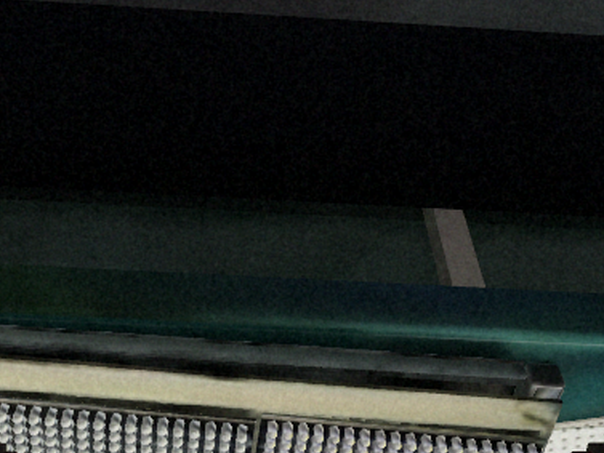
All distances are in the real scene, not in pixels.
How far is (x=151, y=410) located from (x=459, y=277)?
2.296 feet

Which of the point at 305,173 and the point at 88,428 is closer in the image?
the point at 88,428

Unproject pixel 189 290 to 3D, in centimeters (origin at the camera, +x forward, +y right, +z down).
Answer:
(43.5, -5.6, 3.2)

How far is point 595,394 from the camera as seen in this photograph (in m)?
0.461

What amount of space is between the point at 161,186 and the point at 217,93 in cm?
15.6

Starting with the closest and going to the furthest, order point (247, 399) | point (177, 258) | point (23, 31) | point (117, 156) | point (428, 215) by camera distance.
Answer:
point (247, 399)
point (23, 31)
point (117, 156)
point (428, 215)
point (177, 258)

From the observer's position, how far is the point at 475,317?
43.9cm

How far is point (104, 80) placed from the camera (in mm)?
1018

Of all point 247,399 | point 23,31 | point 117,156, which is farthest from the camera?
point 117,156

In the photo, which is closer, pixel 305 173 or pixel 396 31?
pixel 396 31

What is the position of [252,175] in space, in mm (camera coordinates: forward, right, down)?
(1111, -63, -65)

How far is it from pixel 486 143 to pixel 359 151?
0.157 meters

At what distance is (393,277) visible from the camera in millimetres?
1403

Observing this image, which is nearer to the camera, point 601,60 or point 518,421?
point 518,421

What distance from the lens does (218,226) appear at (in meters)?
1.326

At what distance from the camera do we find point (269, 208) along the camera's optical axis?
130.9 centimetres

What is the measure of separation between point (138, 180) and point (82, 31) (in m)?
0.212

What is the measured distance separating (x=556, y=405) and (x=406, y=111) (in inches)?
26.93

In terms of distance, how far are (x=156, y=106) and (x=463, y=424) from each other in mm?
713

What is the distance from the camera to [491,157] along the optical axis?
1107 millimetres

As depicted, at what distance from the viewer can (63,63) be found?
100.2 centimetres

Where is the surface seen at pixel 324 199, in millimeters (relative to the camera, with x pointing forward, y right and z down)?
(1139, 29, -36)

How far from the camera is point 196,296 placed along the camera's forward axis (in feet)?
1.416
